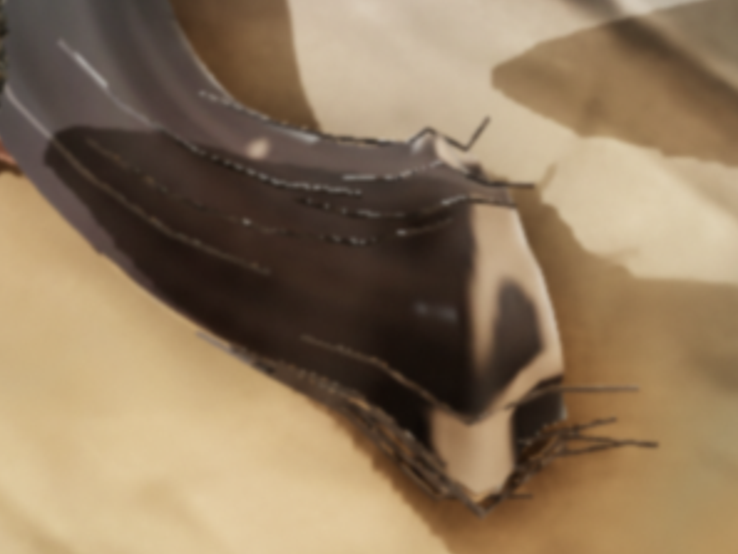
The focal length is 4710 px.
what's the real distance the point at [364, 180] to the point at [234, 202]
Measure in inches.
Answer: 0.5 inches
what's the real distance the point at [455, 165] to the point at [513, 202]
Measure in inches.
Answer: 0.3 inches
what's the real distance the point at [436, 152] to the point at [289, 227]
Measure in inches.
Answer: 0.7 inches
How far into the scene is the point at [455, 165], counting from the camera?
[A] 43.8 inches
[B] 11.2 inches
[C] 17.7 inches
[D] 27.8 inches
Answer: C
